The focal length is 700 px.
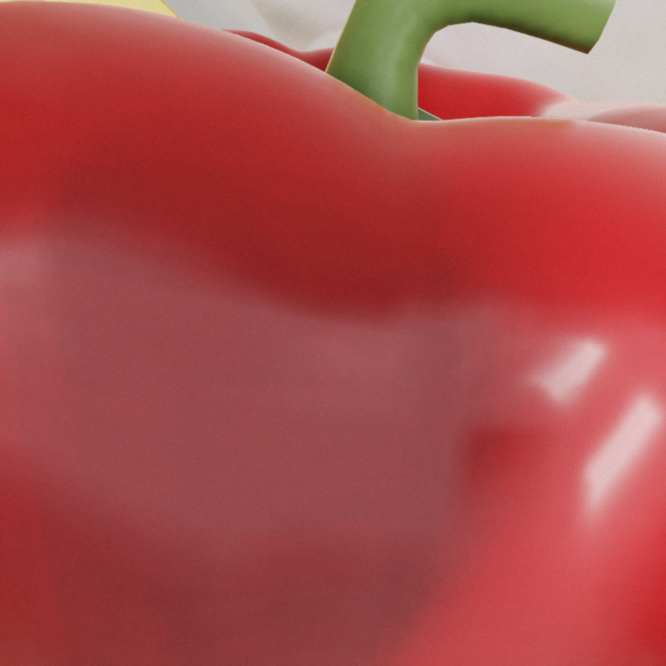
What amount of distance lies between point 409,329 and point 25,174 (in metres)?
0.012

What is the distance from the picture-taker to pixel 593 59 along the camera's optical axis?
0.129 m

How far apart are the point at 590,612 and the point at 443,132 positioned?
0.019m

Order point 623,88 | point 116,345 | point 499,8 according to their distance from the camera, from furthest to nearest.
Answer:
1. point 623,88
2. point 499,8
3. point 116,345

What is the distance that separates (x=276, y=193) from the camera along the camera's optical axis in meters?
0.021

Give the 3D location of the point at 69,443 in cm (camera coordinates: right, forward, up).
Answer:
(-0.7, 2.0, -0.3)

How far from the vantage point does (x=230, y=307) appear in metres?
0.020

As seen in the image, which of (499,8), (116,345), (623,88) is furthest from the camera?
(623,88)

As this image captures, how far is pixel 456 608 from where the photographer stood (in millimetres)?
24

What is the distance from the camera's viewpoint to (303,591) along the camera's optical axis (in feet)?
0.072

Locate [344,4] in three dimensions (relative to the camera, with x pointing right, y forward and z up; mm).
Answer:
(3, 171, 80)

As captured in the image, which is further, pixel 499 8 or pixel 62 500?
pixel 499 8

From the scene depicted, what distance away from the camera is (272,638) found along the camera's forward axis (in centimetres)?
2.2

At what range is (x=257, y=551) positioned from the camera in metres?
0.021

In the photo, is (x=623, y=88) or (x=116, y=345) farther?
(x=623, y=88)

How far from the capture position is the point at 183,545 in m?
0.020

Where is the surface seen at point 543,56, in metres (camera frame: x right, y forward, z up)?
(0.042, 0.139, 0.055)

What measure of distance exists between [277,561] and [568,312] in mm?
12

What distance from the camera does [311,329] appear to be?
0.020 meters

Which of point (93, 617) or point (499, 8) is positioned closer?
point (93, 617)
